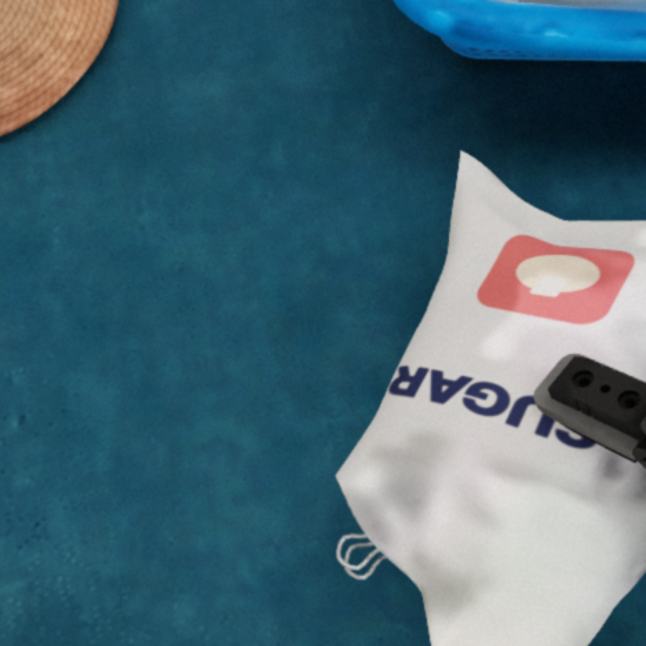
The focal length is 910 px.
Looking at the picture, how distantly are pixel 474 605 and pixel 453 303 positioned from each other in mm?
109

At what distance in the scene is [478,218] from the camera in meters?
0.343

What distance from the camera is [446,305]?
0.325m

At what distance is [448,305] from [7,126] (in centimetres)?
21.4

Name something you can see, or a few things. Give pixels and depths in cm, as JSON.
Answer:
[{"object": "blue basket", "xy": [559, 32], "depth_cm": 34.8}]

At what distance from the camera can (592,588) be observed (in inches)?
10.06

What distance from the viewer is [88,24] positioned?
0.415 meters

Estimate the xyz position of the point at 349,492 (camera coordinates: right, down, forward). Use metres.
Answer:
(0.008, 0.055, 0.291)

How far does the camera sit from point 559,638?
0.837 ft

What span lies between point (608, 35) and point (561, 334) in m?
0.132

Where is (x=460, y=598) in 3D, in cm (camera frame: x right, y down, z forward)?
(4.0, 8.0, 26.2)

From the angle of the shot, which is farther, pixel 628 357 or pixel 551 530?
pixel 628 357

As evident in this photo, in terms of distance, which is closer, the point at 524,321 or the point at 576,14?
the point at 524,321

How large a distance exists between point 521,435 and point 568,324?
0.142 feet

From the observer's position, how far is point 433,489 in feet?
0.910

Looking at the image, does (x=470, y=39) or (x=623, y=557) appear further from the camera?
(x=470, y=39)

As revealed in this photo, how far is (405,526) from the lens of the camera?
0.277 meters

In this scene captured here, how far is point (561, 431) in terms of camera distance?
27.4 centimetres
